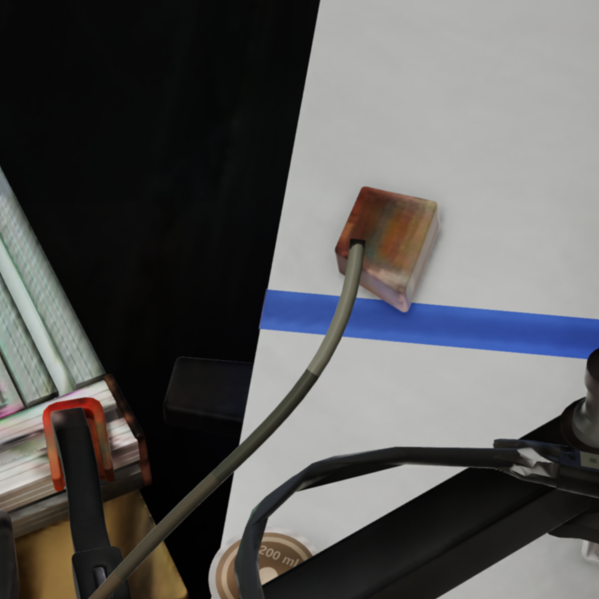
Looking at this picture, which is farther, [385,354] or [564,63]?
[564,63]

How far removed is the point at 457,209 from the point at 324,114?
9.1 centimetres

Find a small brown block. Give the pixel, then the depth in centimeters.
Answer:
[397, 260], 91.3 centimeters

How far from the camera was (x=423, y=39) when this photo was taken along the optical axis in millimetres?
1030

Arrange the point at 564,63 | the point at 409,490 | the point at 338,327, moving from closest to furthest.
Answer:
the point at 338,327 < the point at 409,490 < the point at 564,63

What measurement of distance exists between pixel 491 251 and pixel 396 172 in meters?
0.07

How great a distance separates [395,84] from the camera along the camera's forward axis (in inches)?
39.74

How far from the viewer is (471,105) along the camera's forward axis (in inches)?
39.30

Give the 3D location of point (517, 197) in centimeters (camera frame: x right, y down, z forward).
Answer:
(10.4, -4.9, 95.8)

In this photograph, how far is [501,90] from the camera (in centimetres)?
100.4

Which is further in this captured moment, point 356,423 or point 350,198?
point 350,198

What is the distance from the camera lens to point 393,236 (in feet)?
3.03

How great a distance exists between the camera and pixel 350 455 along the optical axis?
0.47m

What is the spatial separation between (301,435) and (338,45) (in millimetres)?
248

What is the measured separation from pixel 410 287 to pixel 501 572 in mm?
150

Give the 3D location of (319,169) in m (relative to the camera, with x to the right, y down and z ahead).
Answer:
(0.010, -0.063, 0.973)

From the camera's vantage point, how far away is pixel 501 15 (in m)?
1.04

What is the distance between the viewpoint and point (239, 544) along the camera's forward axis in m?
0.78
